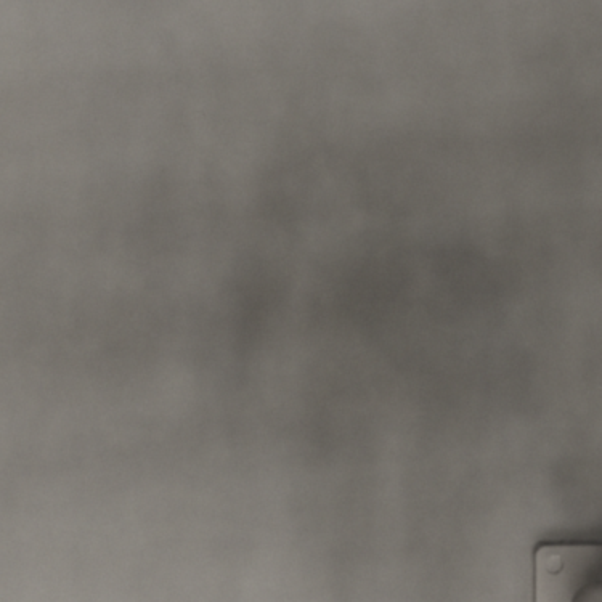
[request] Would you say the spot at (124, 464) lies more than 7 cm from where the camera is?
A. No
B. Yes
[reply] B
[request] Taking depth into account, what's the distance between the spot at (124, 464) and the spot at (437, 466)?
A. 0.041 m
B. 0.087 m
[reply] A
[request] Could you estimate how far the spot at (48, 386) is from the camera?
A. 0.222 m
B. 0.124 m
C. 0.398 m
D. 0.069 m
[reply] B
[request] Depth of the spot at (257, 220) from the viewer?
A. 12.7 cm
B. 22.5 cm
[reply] A
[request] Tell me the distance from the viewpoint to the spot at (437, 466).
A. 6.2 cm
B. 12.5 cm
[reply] B
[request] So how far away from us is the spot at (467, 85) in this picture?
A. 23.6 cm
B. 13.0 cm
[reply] B
